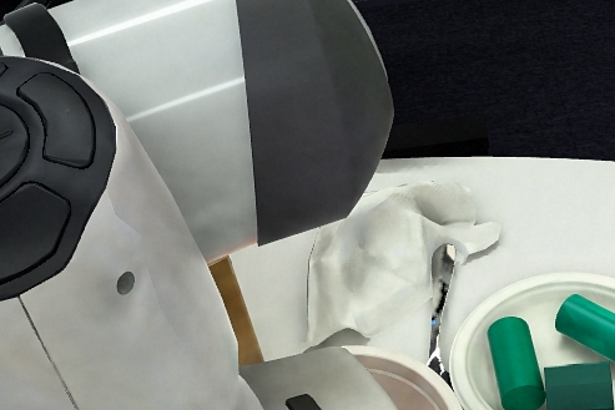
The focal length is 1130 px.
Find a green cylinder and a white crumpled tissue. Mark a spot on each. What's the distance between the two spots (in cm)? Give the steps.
Green cylinder: pixel (529, 385), depth ~ 69.6 cm
White crumpled tissue: pixel (398, 232), depth ~ 81.3 cm
Offset across the image ~ 12.9 cm
Depth offset = 81.3 - 69.6 = 11.7 cm
Distance = sqrt(offset across the image**2 + depth offset**2) = sqrt(12.9**2 + 11.7**2) = 17.4 cm
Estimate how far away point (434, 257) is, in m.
0.823
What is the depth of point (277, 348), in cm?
78.4
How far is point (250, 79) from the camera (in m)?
0.340
